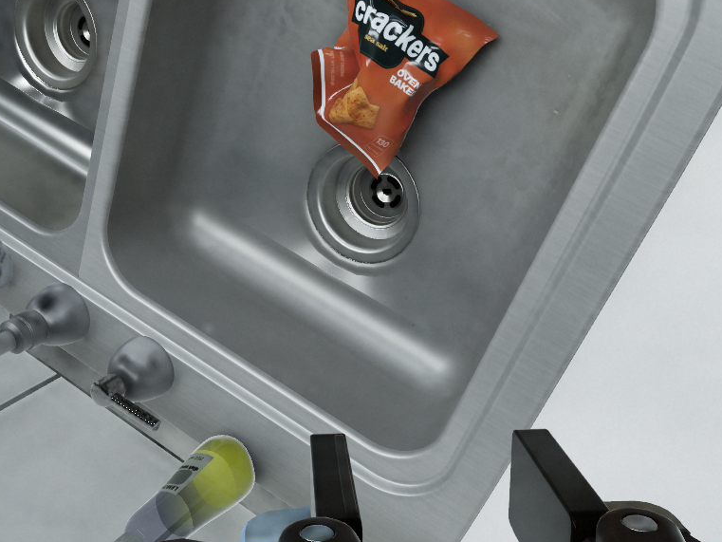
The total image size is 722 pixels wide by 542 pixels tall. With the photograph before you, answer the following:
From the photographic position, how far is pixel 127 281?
0.77m

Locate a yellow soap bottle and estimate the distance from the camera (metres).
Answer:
(224, 484), 0.706 metres

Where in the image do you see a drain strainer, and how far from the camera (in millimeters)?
(390,196), 817 millimeters

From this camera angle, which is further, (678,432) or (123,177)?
(123,177)

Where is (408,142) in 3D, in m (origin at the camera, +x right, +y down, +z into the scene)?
(0.040, -0.109, 0.731)

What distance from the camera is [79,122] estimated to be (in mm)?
885

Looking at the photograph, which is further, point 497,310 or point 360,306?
point 360,306

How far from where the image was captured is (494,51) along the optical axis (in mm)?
671

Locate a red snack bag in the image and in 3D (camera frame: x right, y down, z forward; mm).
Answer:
(398, 21), at (27, -186, 642)

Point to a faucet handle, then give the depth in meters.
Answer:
(116,386), 0.713 meters

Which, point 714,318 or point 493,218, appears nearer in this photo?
point 714,318

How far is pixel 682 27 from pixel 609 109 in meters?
0.13

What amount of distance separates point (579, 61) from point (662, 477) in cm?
30.6

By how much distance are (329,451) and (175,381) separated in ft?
2.05

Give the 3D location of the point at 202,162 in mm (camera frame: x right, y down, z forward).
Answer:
(-152, -104, 812)

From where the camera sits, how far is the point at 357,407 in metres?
0.72

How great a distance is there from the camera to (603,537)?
0.406ft

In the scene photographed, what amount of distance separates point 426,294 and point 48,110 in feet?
1.50

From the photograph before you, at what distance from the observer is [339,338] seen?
2.592ft

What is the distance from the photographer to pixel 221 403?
0.74 m

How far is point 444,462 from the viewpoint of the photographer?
0.66m
